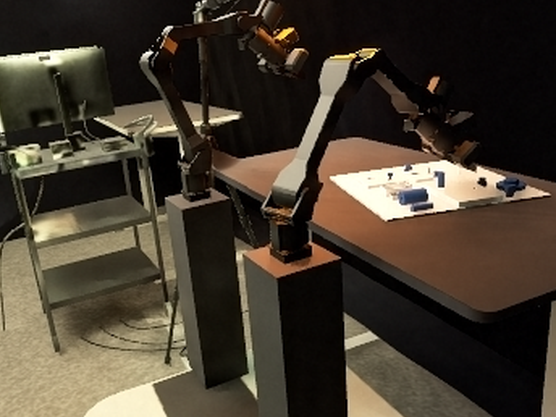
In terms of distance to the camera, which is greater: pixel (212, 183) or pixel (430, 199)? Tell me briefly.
pixel (212, 183)
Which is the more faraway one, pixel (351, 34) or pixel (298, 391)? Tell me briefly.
Probably pixel (351, 34).
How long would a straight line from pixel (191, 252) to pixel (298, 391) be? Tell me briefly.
Around 0.52 m.
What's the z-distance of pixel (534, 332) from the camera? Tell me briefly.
Approximately 1.99 m.
